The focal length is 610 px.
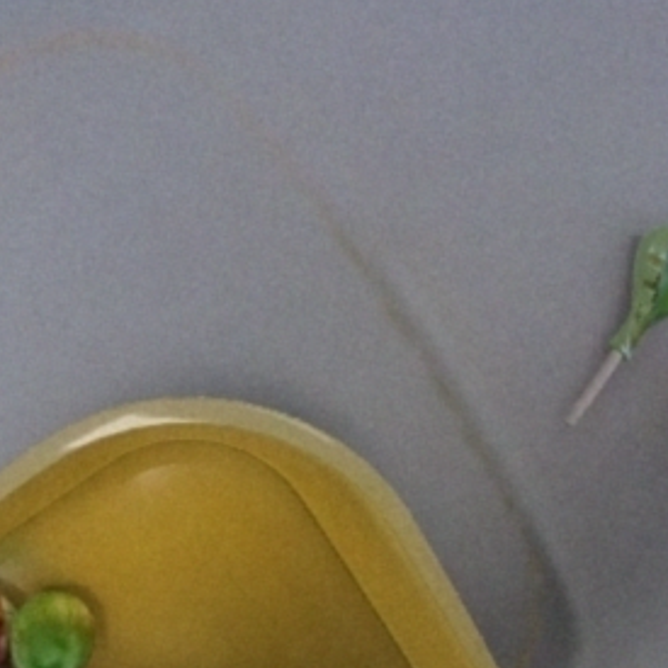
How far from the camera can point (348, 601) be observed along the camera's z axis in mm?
174

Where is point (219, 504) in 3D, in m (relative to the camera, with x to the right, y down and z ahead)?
(-0.032, 0.048, 0.166)

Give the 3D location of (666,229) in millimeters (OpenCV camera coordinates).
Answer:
(116, -38, 190)

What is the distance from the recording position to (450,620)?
0.112 m

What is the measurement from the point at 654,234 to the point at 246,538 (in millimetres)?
167

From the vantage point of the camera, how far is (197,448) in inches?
6.48

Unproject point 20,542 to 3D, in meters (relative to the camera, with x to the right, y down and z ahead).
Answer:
(-0.089, 0.060, 0.152)

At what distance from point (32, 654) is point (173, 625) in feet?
0.148

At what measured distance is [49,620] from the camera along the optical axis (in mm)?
134

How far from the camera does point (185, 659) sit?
0.162 meters

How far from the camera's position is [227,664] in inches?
6.50

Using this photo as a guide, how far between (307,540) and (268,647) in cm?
3.6

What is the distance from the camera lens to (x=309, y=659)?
17.1 cm

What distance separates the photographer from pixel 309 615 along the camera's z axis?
0.562 feet

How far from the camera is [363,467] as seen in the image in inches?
4.30
